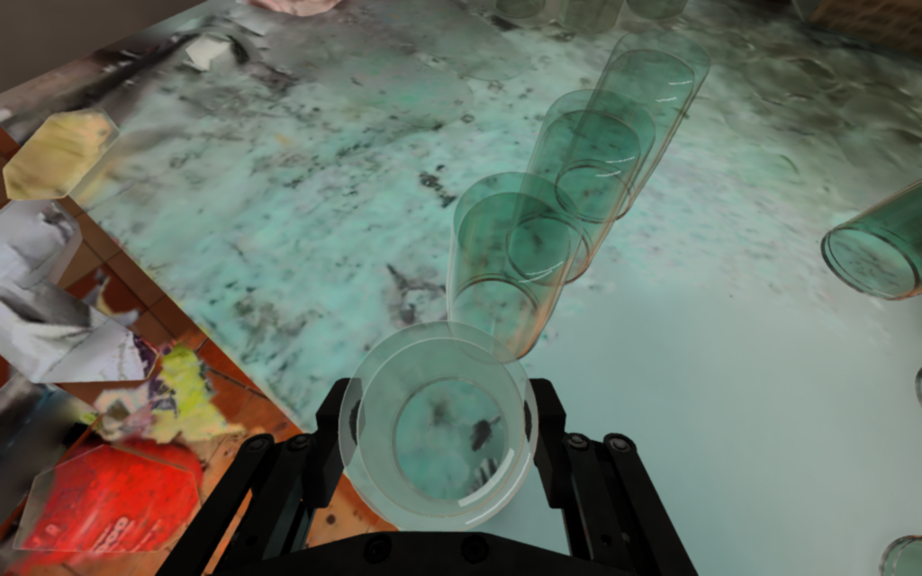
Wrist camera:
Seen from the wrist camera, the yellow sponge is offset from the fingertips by 322 mm to the left.
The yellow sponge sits 265 mm from the camera.
